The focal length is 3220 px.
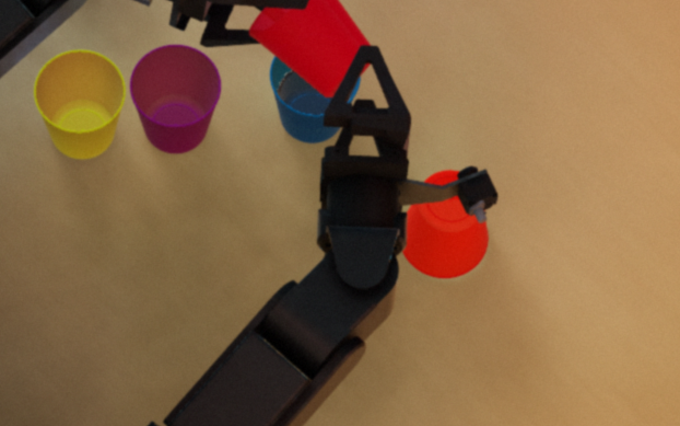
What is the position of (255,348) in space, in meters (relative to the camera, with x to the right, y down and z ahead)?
(-0.065, 0.105, 2.483)

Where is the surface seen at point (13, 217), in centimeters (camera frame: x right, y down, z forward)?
(-27.8, 0.4, 273.8)

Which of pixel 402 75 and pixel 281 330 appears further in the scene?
pixel 402 75

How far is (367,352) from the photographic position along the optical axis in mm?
2704

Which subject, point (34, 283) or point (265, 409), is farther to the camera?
point (34, 283)

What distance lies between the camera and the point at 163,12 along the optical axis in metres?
2.819

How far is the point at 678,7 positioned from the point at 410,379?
1.401ft

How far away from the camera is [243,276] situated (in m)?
2.726

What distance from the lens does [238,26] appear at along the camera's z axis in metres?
2.817

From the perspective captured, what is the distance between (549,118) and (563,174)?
0.054 meters

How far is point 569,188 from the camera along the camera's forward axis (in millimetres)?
2771

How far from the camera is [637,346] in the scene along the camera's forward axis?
2.717 m

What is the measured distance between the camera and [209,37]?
2.638 metres

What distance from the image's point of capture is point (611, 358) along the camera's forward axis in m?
2.712

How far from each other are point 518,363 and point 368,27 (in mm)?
335

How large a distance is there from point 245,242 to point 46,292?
6.85 inches

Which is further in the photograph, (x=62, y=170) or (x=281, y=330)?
(x=62, y=170)
